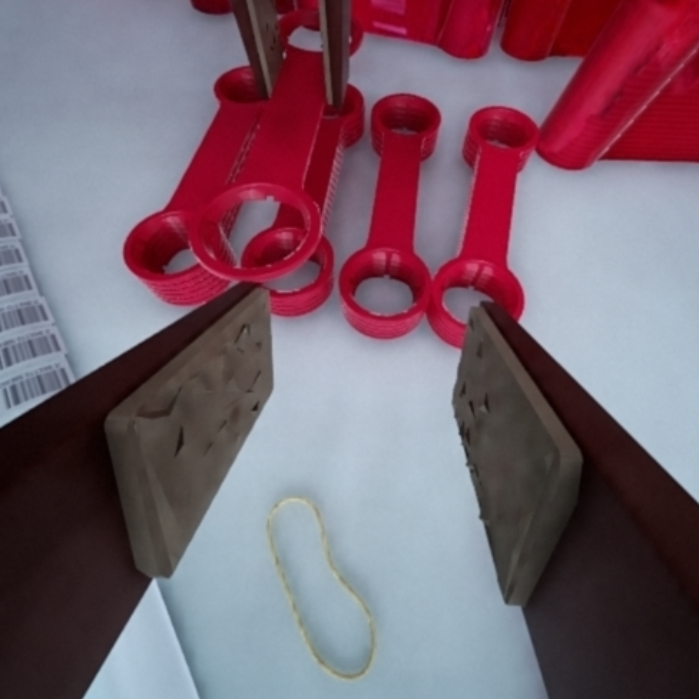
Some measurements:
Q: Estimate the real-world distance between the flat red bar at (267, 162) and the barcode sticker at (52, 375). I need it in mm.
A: The distance is about 119 millimeters.
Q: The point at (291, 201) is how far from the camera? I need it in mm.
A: Approximately 115 millimeters.
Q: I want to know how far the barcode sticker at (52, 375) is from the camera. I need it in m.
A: I'd estimate 0.152 meters.
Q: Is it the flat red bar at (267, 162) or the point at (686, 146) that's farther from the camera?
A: The point at (686, 146).
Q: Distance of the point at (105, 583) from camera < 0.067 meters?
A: Yes.
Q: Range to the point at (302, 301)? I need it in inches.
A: Roughly 5.9 inches.
